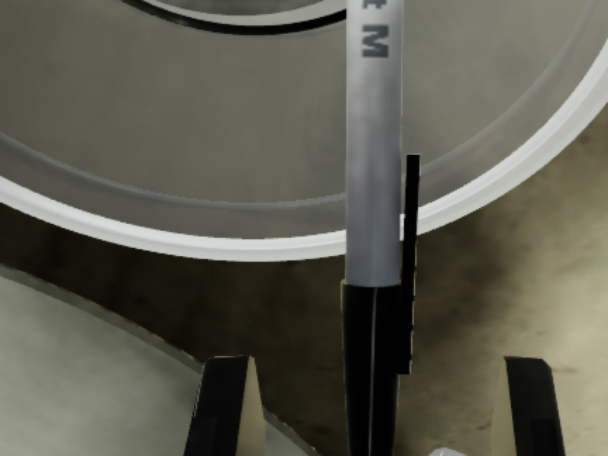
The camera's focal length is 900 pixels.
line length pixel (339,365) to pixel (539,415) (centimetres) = 15.0
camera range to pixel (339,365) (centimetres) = 26.4
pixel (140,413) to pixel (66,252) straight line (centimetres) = 9.2
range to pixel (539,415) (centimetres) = 11.6
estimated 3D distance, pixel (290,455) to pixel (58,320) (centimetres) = 4.7
